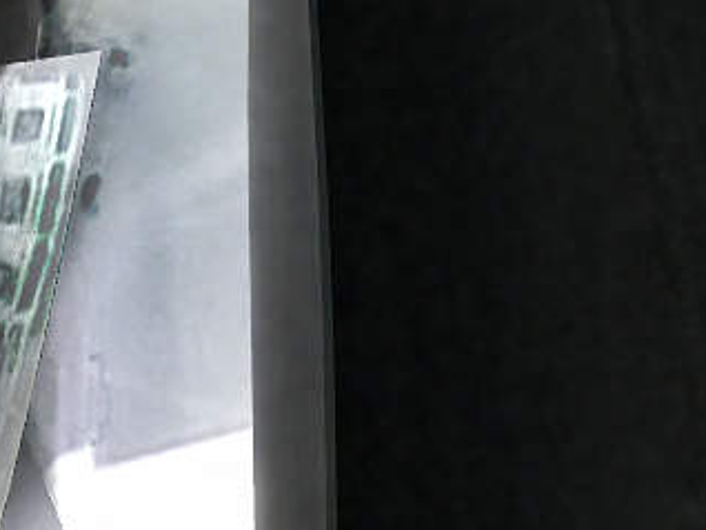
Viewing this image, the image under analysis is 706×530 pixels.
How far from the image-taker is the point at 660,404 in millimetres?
189

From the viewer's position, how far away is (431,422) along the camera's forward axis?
0.171 metres

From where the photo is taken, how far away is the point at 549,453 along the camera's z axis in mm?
181

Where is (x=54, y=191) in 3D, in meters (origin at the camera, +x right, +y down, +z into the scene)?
(-0.086, -0.021, 0.327)

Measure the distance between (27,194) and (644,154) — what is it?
192 mm

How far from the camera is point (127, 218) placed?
31.9cm

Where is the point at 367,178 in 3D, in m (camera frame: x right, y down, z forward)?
(0.002, -0.013, 0.179)

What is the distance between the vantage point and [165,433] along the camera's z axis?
0.943ft

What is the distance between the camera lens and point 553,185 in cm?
20.3

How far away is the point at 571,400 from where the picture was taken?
0.186 metres

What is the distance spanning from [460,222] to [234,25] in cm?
15.9

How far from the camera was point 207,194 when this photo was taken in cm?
31.0

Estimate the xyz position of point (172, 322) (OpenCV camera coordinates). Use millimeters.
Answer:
(-47, 15, 299)

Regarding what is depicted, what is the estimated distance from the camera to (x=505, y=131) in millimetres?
205
